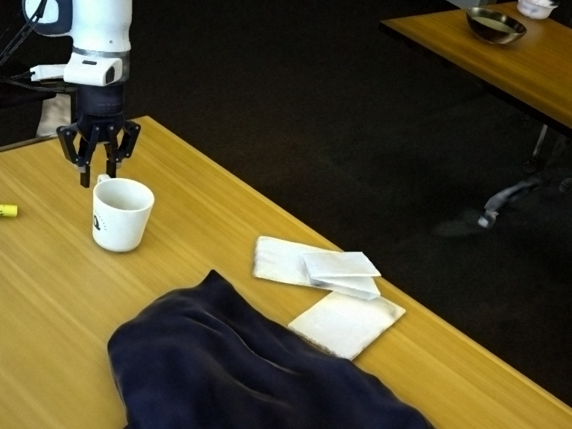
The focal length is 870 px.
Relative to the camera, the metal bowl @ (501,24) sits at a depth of 2.84 meters.
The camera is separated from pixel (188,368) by 1.09 meters.
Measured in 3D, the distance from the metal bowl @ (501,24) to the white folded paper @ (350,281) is 1.69 meters.
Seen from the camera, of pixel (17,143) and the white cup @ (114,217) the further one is pixel (17,143).
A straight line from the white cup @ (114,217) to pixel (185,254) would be 0.15 meters long.
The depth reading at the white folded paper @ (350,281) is 1.44 meters.
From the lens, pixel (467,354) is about 1.41 meters away.
